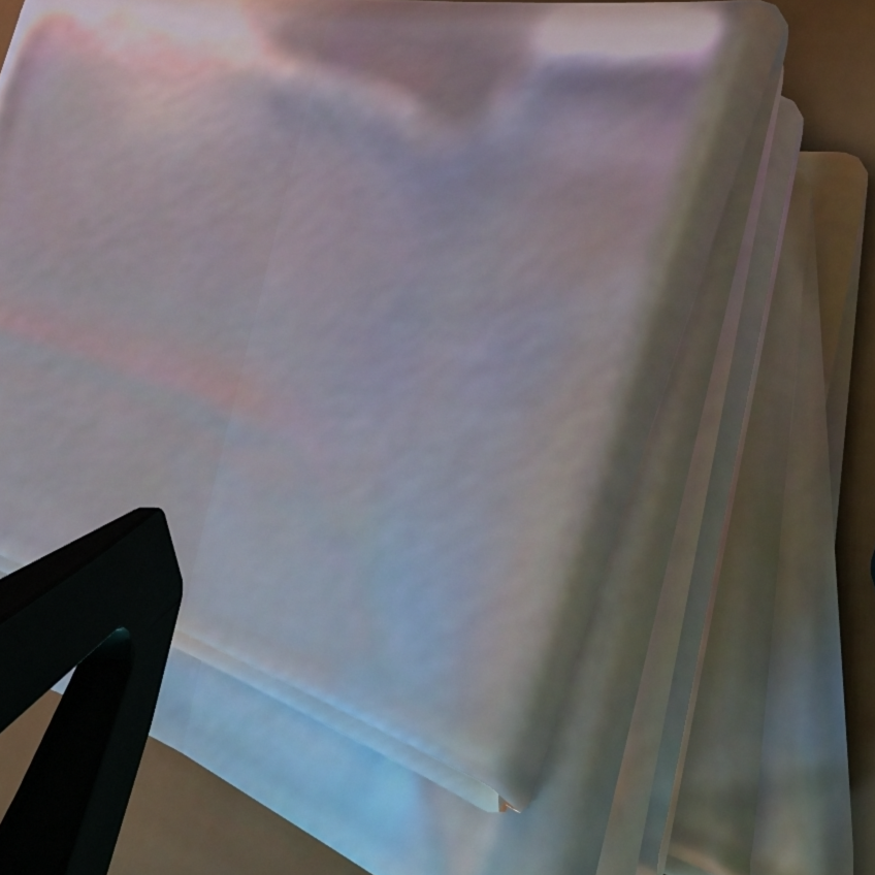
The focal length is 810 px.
Looking at the image, is the surface at <258, 381> situated on the gripper's left or right?
A) right
B) left

B

How much reach is still needed along the approach axis to get level with the surface at <258, 381>?
A) 0.057 meters
B) 0.027 meters

A

